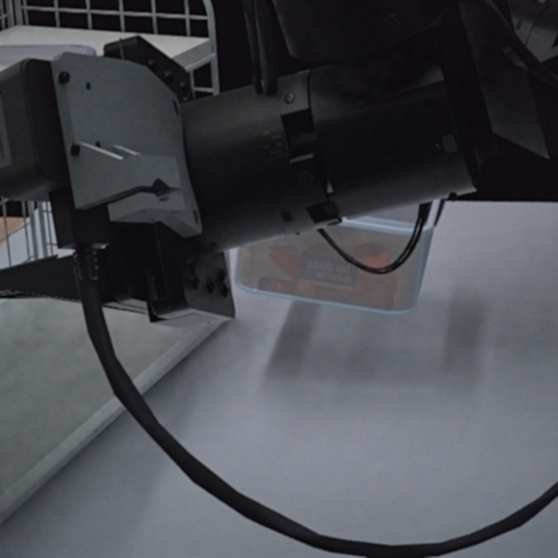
- depth to the spot at (520,180): 2.027 m
- the spot at (227,225) camera depth: 0.555 m
- the spot at (209,475)-the spot at (375,268) closer to camera: the spot at (209,475)
